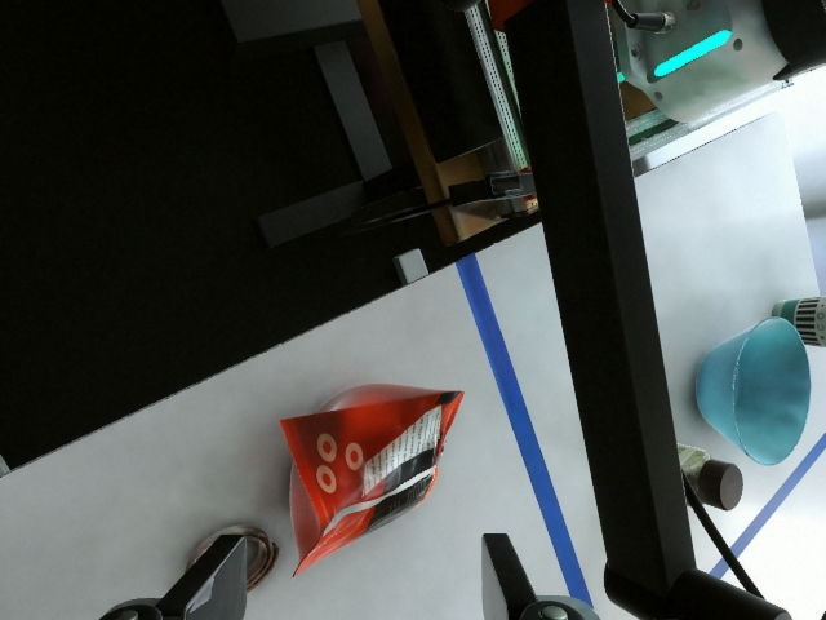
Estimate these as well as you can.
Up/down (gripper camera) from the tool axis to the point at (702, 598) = down
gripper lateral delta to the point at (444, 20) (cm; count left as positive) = -3.7
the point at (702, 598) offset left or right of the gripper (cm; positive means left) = -10.5
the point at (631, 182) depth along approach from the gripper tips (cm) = 0.7
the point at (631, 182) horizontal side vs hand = right
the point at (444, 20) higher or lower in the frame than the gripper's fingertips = higher
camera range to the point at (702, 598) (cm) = 15.9
